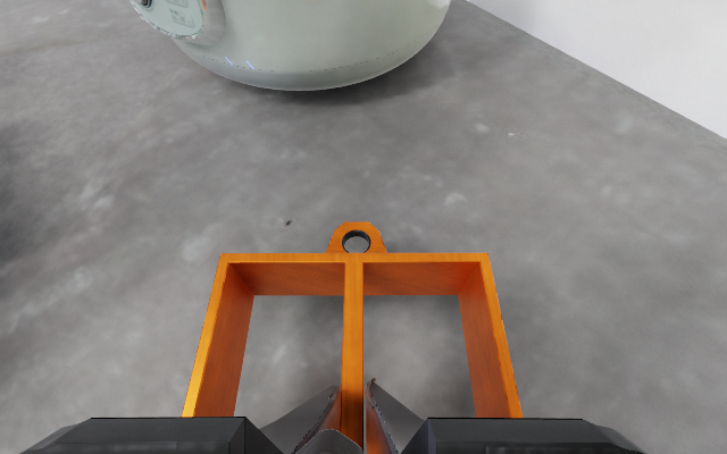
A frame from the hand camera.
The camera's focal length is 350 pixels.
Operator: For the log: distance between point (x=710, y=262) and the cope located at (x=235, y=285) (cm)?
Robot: ~26.2 cm
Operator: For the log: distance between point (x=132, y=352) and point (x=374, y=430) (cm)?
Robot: ~15.2 cm
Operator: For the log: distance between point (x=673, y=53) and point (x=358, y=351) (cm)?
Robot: ~31.6 cm
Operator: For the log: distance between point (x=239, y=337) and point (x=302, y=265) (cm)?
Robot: ~4.2 cm
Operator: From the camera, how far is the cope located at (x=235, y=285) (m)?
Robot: ~0.137 m
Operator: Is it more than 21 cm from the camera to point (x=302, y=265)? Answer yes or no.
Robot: No
